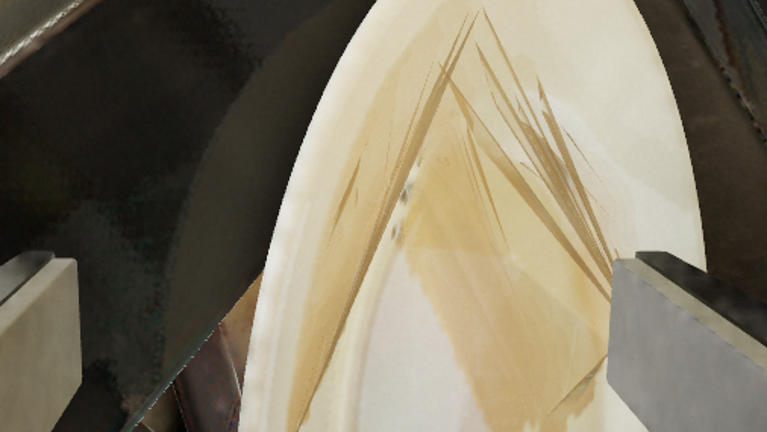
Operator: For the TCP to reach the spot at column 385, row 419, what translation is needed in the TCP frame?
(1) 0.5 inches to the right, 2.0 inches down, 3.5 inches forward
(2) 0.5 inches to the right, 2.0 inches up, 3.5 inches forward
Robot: 1
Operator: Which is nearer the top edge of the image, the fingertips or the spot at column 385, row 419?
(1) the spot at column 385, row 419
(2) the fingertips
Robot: 2
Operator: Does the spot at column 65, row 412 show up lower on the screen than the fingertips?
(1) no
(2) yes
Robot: 2
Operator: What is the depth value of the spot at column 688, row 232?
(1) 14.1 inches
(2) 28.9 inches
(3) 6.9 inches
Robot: 1
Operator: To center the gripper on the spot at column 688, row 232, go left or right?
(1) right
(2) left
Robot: 1
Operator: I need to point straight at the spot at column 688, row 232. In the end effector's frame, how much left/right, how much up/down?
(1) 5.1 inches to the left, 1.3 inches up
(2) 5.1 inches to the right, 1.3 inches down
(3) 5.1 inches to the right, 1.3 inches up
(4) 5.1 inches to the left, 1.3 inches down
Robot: 2
